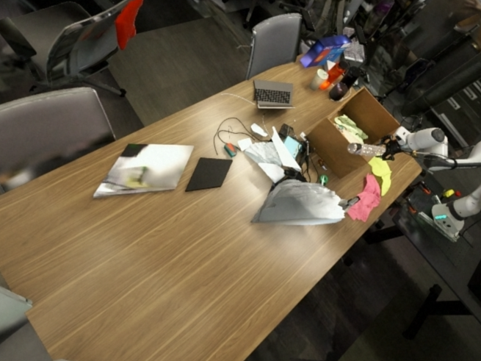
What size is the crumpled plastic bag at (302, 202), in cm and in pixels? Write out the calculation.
Actual size ≈ 39.1 cm
Edges: (263, 202), (339, 202)
Size in pixels = 339 - 263 = 76 px
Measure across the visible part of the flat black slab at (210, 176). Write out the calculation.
Actual size ≈ 17.1 cm
Edges: (194, 169), (223, 182)
Size in pixels = √((223 - 194)² + (182 - 169)²) = 32 px
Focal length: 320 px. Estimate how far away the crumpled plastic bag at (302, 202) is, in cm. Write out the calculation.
Depth = focal length · actual size / size in pixels = 320 · 39.1 / 76 = 164.6 cm
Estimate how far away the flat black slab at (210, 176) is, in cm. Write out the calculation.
Depth = focal length · actual size / size in pixels = 320 · 17.1 / 32 = 171.0 cm
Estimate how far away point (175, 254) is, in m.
1.534
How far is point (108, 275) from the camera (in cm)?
140.4
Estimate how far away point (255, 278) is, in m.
1.614
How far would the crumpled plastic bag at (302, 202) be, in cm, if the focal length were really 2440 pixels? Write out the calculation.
Depth = focal length · actual size / size in pixels = 2440 · 39.1 / 76 = 1255.3 cm
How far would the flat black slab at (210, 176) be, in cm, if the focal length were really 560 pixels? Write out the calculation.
Depth = focal length · actual size / size in pixels = 560 · 17.1 / 32 = 299.2 cm
